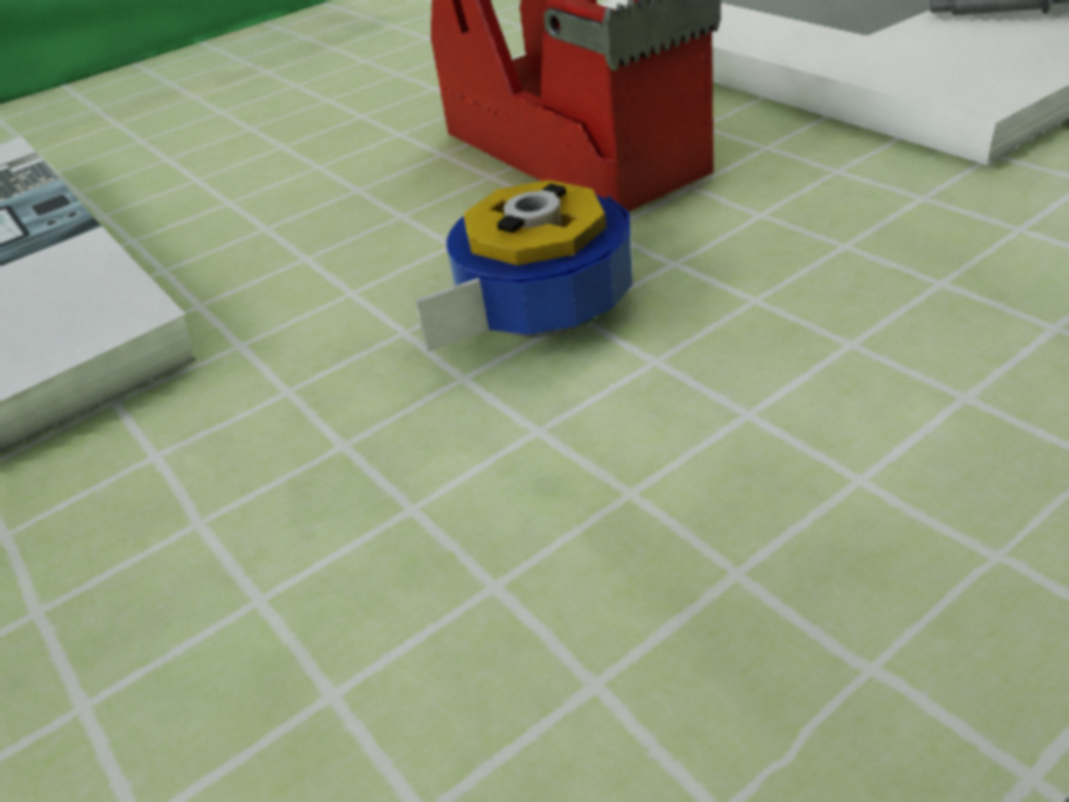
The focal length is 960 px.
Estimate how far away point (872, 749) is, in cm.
19.9
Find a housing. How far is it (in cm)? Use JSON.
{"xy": [573, 121], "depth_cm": 38.2}
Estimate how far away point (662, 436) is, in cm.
28.3
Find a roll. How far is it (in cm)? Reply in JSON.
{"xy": [578, 301], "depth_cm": 31.0}
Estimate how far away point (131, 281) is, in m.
0.35
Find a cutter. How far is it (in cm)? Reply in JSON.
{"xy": [617, 42], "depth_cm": 34.5}
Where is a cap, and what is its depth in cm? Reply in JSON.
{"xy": [485, 229], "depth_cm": 32.0}
